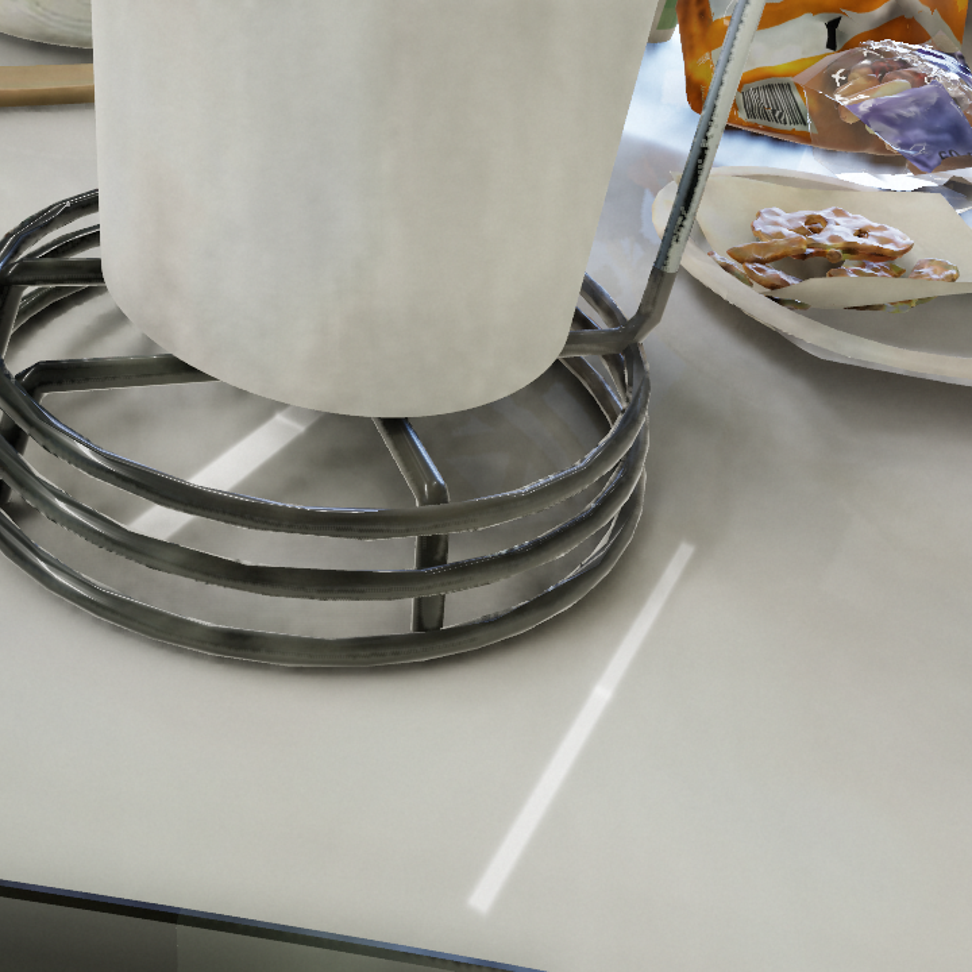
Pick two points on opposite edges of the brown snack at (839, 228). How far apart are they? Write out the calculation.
Actual size: about 5.7 cm
Endpoints: (754, 220), (907, 236)
Apparent size = sqrt((907 - 754)^2 + (236 - 220)^2) = 154 px
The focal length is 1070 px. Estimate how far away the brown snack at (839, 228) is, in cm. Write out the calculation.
Depth = focal length * actual size / apparent size = 1070 * 5.7 / 154 = 39.6 cm
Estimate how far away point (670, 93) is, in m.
0.539
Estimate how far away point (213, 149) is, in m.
0.181
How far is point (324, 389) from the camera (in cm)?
20.5
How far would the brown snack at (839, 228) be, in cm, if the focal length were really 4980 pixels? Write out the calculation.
Depth = focal length * actual size / apparent size = 4980 * 5.7 / 154 = 184.3 cm
